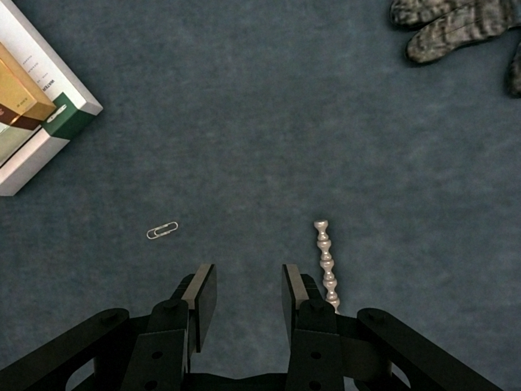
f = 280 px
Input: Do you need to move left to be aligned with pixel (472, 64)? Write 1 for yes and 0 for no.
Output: 0
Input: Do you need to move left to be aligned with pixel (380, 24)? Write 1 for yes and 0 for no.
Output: 0
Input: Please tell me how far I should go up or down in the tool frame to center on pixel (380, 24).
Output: up: 16.4 cm
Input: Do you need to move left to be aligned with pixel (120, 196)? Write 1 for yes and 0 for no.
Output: 1
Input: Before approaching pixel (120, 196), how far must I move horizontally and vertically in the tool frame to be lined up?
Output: left: 11.4 cm, then up: 2.8 cm
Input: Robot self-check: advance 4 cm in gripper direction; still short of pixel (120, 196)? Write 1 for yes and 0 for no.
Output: 1
